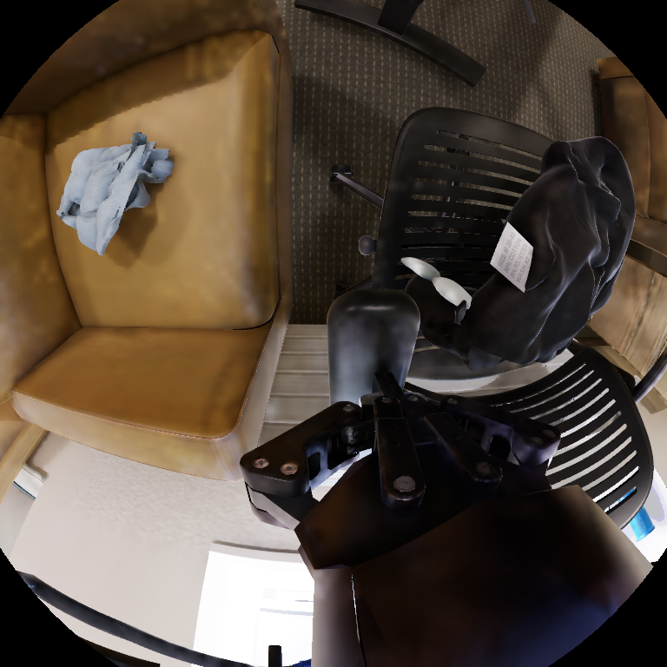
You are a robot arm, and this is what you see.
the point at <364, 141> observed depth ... 66.7 cm.
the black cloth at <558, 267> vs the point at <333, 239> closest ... The black cloth at <558, 267>.
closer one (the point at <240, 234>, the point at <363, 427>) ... The point at <363, 427>.
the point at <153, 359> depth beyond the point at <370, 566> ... 35.9 cm.
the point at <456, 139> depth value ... 29.7 cm.
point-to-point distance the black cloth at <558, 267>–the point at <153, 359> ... 56.0 cm.
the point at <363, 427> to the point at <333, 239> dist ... 79.1 cm.
